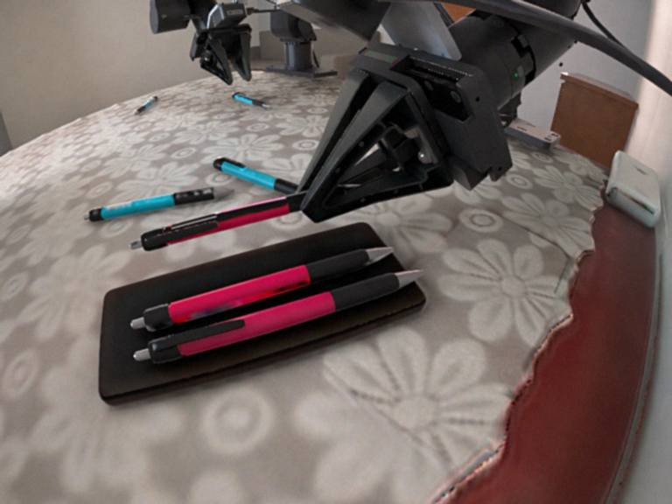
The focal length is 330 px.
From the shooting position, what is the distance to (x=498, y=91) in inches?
5.74

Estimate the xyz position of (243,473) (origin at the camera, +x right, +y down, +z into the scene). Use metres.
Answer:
(-0.034, 0.083, 0.101)

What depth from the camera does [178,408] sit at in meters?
0.119

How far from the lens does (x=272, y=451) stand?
0.108m

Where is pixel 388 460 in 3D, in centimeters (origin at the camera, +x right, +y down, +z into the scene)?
(2.0, 7.8, 10.6)

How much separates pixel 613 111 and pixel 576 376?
1.647 m

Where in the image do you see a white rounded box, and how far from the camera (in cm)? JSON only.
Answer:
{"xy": [641, 206], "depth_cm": 23.1}

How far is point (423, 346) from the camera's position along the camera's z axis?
0.147 meters

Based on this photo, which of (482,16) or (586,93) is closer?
(482,16)

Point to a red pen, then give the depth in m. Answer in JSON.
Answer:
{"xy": [221, 330], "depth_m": 0.129}

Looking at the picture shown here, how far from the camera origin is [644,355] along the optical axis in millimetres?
129

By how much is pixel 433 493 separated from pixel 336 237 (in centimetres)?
14.5

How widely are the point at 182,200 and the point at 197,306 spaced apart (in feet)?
0.425

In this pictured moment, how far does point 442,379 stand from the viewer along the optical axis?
133 millimetres

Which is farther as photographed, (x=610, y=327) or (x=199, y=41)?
(x=199, y=41)

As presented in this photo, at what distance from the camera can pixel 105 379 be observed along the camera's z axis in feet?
0.384

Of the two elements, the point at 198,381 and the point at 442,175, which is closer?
the point at 198,381

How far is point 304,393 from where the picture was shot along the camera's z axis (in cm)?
12.9

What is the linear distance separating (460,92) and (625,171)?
338 millimetres
